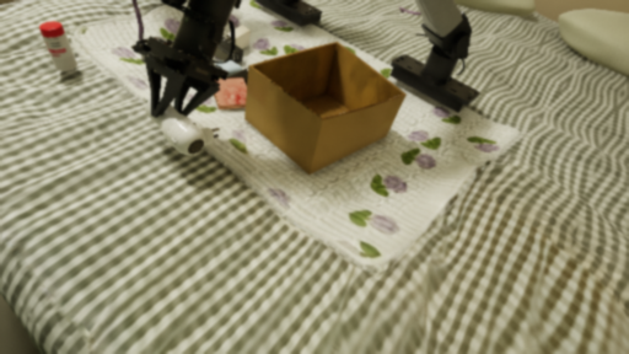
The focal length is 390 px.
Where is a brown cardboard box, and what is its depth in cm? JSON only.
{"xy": [349, 95], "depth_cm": 81.1}
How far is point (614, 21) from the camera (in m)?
1.278
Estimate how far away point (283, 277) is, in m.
0.481
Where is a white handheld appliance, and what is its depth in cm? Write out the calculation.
Pixel: (177, 123)
Endpoints: (147, 115), (207, 144)
Size in pixels = √((207 − 147)² + (144 − 115)²) = 67 px
Real size ≈ 9.9 cm
Distance = focal length × real size / size in pixels = 390 × 9.9 / 67 = 57.6 cm
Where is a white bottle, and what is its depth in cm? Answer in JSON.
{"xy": [57, 52], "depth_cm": 68.0}
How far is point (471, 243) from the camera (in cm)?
56.2
